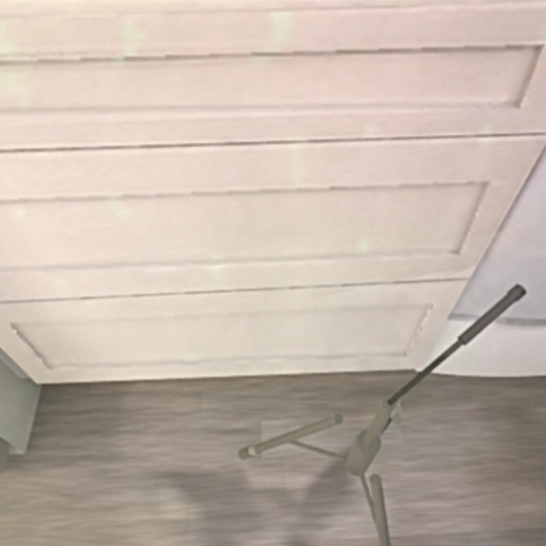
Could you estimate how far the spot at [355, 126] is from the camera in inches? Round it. 21 inches
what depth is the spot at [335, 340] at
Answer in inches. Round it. 36 inches
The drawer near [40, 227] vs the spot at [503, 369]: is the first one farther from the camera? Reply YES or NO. NO
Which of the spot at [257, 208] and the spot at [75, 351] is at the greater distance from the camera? the spot at [75, 351]
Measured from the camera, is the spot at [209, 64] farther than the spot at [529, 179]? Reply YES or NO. NO
